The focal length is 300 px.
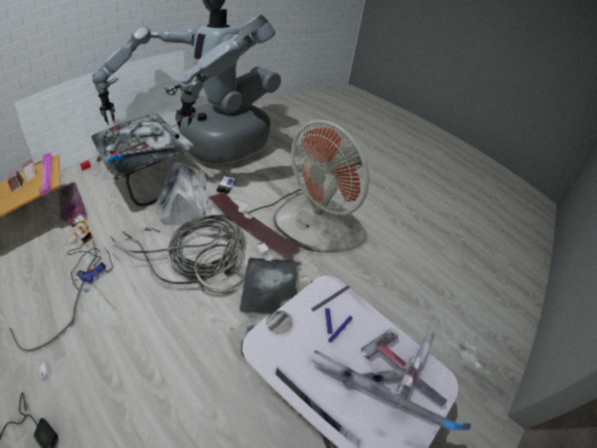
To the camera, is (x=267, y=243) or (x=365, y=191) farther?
(x=267, y=243)

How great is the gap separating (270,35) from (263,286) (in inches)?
40.63

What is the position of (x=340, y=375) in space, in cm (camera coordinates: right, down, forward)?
(10.7, 39.1, 69.8)

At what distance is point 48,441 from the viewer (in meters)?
0.566

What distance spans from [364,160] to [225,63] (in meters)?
0.686

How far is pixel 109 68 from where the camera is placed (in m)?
1.323

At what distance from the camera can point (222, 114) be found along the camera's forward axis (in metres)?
1.753

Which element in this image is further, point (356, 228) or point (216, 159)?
point (216, 159)

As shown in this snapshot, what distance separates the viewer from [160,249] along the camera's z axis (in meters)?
1.239

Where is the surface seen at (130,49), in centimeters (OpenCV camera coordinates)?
(-98.5, -102.3, 134.4)

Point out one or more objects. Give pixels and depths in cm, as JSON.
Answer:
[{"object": "clear plastic bag", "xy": [184, 204], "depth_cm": 137.7}, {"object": "dark grey sheet", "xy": [260, 289], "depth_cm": 120.7}, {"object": "grey cable coil", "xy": [201, 267], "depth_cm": 122.1}, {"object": "black adapter", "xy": [46, 435], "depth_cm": 58.0}, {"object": "grey pipe", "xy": [395, 396], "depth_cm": 65.8}, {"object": "long brown sandpaper strip", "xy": [240, 218], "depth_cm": 149.7}]

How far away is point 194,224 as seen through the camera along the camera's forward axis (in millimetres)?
1392

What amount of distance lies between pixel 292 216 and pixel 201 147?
696 mm

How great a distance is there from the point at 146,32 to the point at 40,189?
1.052 m

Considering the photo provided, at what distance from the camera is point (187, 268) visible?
1.212m

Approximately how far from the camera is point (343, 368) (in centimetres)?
70.3

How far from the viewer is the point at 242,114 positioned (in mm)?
1778

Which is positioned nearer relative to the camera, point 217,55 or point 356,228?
point 217,55
